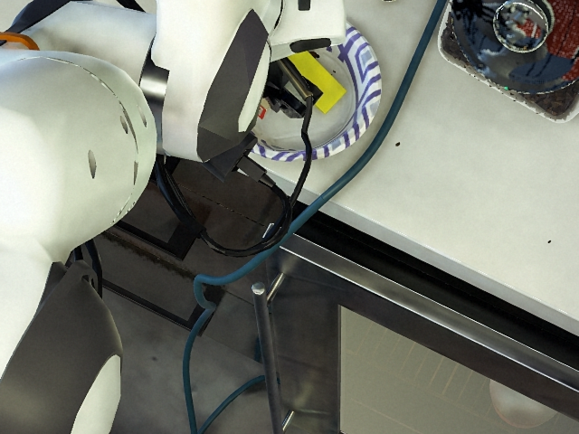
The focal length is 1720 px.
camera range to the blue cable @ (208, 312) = 1.9 metres
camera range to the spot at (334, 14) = 1.3 metres
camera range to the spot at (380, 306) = 1.6 metres
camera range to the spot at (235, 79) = 1.2 metres
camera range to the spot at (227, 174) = 1.3 metres
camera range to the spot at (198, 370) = 2.4 metres
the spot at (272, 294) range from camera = 1.6 metres
